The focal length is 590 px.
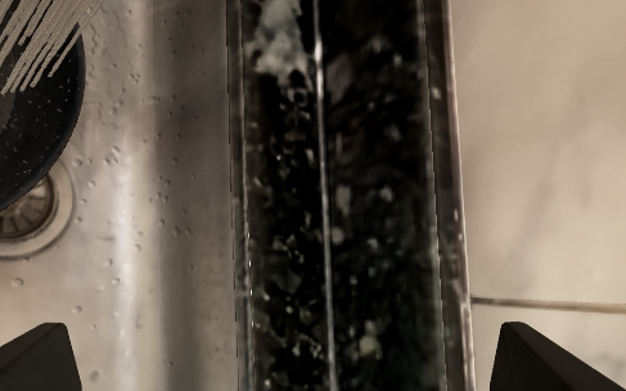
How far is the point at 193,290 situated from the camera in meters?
0.474

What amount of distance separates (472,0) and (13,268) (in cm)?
40.3

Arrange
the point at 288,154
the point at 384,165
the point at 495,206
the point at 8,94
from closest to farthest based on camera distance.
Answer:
1. the point at 495,206
2. the point at 384,165
3. the point at 288,154
4. the point at 8,94

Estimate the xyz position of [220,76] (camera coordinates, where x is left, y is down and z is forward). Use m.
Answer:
(0.071, -0.091, 0.456)

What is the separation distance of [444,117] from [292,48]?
0.468ft

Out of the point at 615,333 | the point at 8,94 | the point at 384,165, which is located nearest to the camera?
the point at 615,333

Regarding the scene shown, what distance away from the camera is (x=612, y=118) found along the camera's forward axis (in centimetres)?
31.4

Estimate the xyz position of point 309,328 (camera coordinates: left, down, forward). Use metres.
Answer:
(0.003, 0.100, 0.446)

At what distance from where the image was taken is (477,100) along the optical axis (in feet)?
1.255

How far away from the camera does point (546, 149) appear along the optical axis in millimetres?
343

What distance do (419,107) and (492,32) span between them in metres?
0.064

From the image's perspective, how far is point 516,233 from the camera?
1.173ft

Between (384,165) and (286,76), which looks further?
(286,76)

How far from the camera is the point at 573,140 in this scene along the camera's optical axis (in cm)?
33.0

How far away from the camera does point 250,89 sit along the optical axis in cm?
43.5

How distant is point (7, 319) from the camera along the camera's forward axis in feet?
1.546

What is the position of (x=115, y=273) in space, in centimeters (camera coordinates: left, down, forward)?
(17.2, 6.8, 51.7)

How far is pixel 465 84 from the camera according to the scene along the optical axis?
0.390 meters

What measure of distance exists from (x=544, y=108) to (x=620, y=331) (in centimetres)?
12.9

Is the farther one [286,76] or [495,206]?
[286,76]

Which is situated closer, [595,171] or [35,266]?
[595,171]

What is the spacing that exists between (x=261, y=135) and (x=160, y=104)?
13.2cm

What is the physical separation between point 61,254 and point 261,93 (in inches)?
8.77
